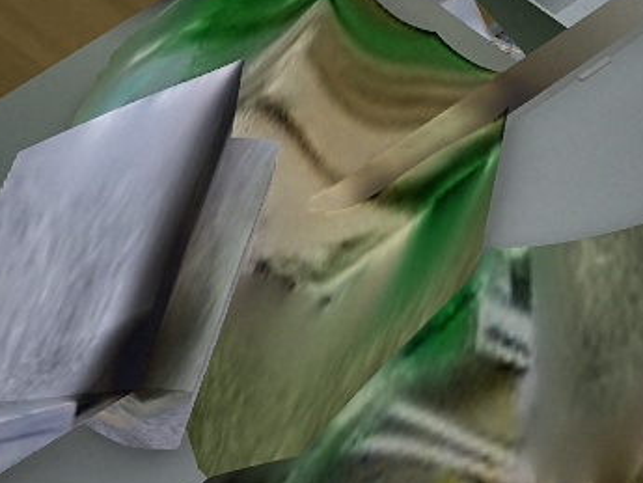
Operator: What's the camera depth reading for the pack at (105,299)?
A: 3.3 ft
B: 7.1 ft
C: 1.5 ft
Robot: B
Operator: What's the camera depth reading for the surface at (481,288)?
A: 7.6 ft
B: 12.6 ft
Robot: A
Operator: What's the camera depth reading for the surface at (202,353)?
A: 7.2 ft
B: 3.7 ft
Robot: A
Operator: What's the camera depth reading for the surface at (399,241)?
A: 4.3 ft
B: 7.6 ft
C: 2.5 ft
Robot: B
